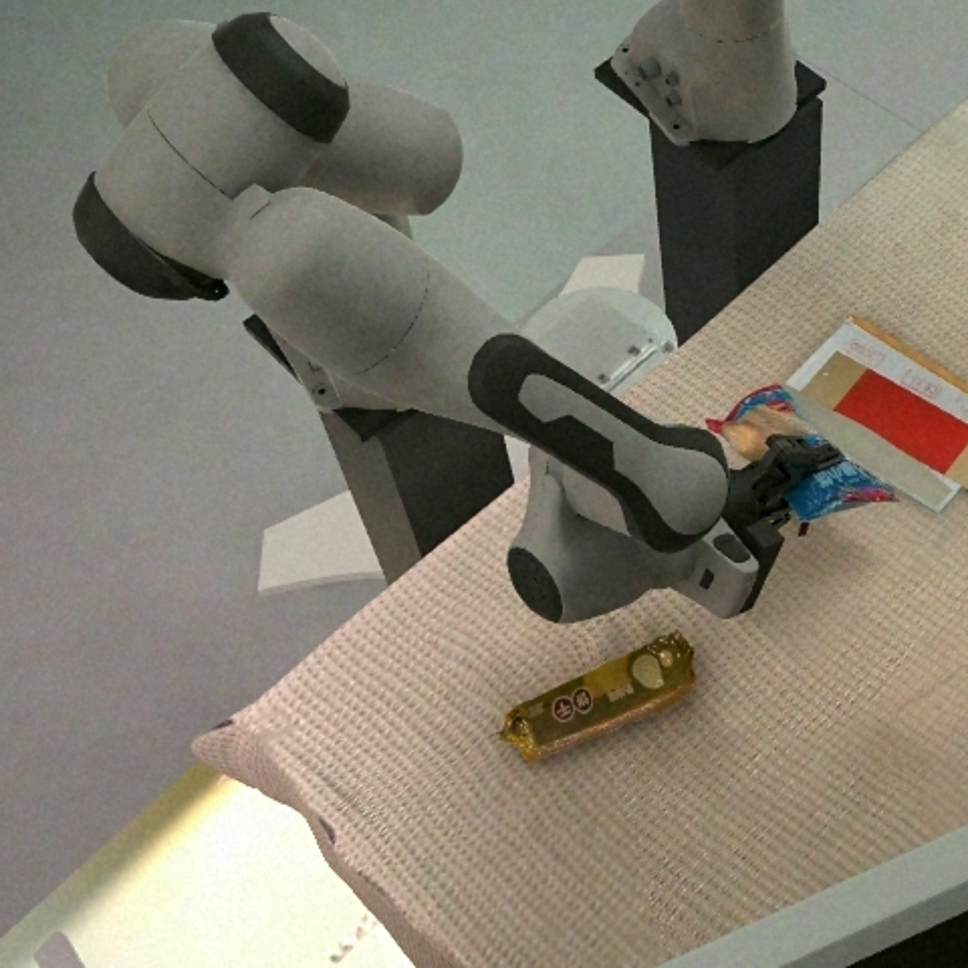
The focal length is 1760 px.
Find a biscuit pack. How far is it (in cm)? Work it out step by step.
Location: (569, 710)
Endpoints: (517, 744), (693, 658)
Apparent size = √((693 − 517)² + (744 − 658)²) = 196 px
True size ≈ 17.5 cm
Distance = focal length × true size ÷ apparent size = 1760 × 17.5 ÷ 196 = 157.1 cm
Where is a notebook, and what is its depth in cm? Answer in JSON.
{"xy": [884, 464], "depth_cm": 171.5}
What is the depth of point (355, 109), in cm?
143.6
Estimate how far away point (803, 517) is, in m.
1.558
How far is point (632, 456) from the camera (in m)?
1.298
